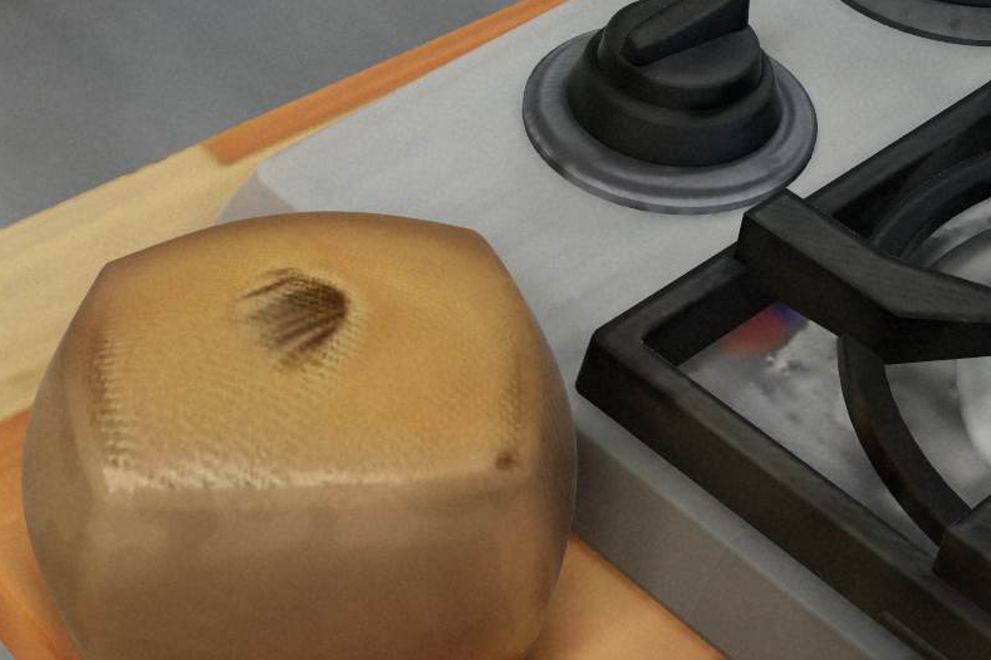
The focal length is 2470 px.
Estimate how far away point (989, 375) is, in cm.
37.1
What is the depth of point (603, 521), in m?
0.36
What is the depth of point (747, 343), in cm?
38.2
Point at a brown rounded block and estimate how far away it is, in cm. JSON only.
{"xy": [425, 417], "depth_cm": 31.6}
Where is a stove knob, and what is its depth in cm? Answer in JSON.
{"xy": [660, 67], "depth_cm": 40.6}
